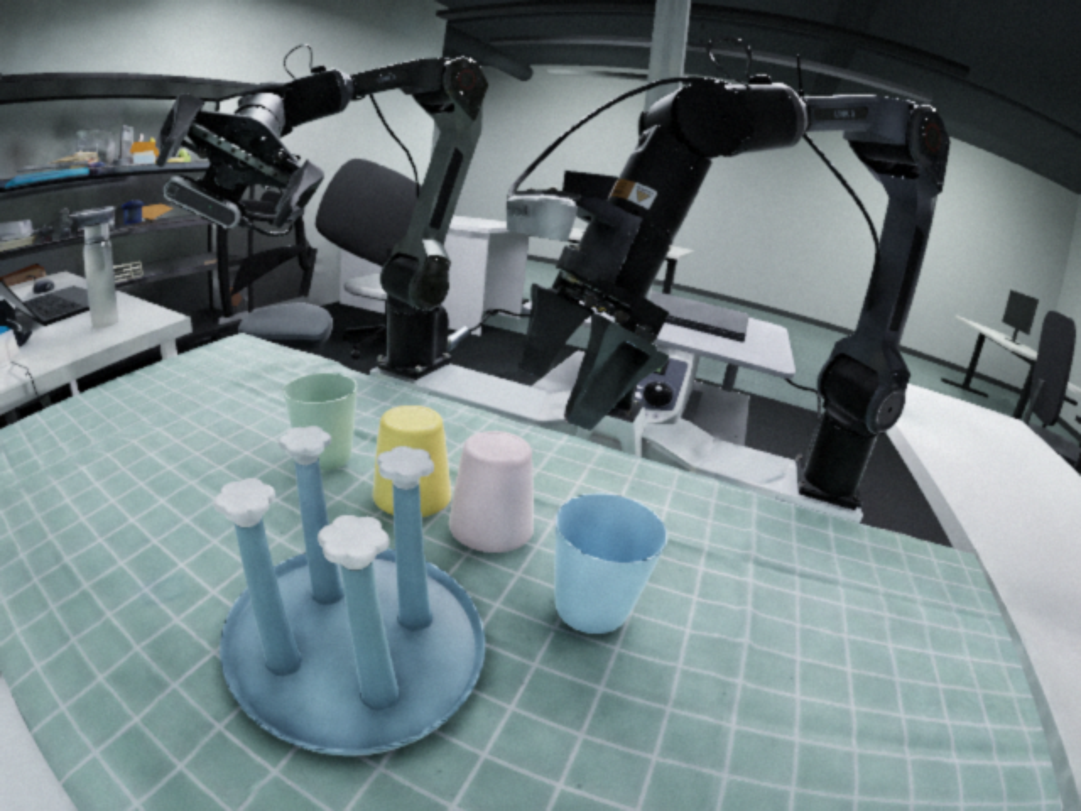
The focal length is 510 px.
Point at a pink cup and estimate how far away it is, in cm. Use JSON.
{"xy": [504, 526], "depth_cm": 40.4}
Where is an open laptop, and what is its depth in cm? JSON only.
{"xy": [63, 298], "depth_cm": 96.7}
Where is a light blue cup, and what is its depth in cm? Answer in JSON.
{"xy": [602, 595], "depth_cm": 31.0}
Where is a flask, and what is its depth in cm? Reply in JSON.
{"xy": [103, 274], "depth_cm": 77.2}
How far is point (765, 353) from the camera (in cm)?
86.4
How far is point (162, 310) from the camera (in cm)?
95.3
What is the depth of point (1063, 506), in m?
0.560
